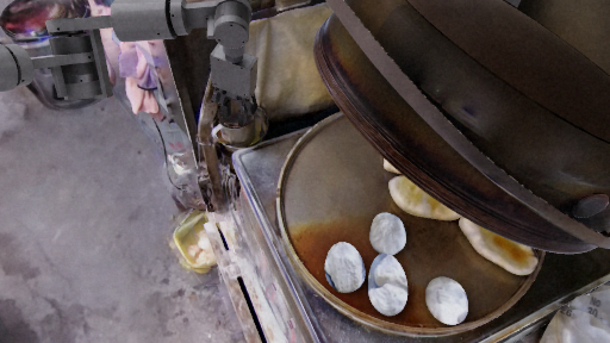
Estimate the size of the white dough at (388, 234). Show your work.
Real size ≈ 7.8 cm
Edges: (369, 234), (406, 234)
Size in the image = 406 - 369 = 37 px
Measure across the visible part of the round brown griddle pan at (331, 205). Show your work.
Real size ≈ 53.9 cm
Edges: (281, 169), (496, 317)
Size in the image = √((496 - 281)² + (317 - 169)²) = 261 px
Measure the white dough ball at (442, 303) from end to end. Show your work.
Real size ≈ 8.2 cm
Edges: (432, 314), (461, 286)
Size in the image = √((461 - 432)² + (314 - 286)²) = 40 px
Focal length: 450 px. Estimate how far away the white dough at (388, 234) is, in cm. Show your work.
Depth = focal length × real size / size in the image = 450 × 7.8 / 37 = 94.9 cm
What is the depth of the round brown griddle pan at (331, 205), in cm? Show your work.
Depth = focal length × real size / size in the image = 450 × 53.9 / 261 = 92.9 cm
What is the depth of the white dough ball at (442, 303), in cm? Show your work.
Depth = focal length × real size / size in the image = 450 × 8.2 / 40 = 92.2 cm
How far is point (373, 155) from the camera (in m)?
1.088
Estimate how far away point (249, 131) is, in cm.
112.4
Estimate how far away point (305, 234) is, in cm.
95.8
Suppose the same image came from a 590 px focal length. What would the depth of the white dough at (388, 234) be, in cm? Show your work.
Depth = focal length × real size / size in the image = 590 × 7.8 / 37 = 124.4 cm
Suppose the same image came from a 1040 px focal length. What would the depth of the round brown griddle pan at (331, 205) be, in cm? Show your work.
Depth = focal length × real size / size in the image = 1040 × 53.9 / 261 = 214.8 cm
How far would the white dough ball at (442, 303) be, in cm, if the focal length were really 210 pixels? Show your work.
Depth = focal length × real size / size in the image = 210 × 8.2 / 40 = 43.0 cm
